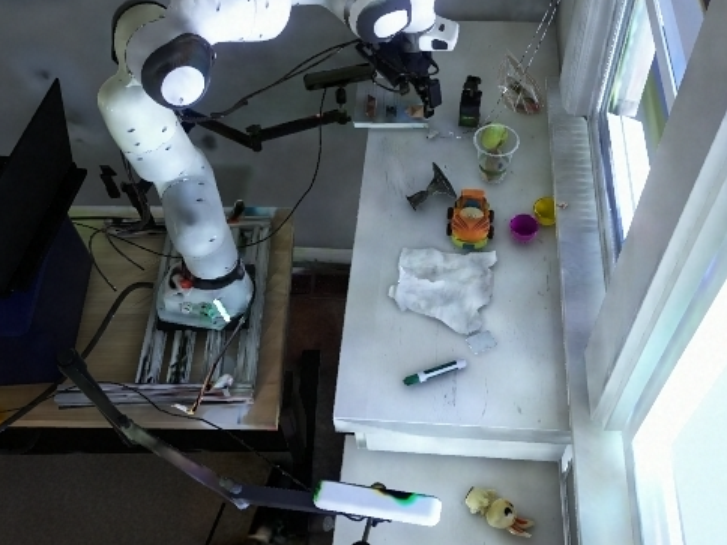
So how far away from us is the laptop @ [11, 227] in this picture in feet? Spell it out. Answer: five feet
What's the distance between the laptop @ [11, 227] and the clear cup @ [499, 162] in feet? Spell it out. Answer: three feet
What's the z-distance of the white crumpled paper @ [427, 277] from the camera in feet? Spell it out. Answer: five feet
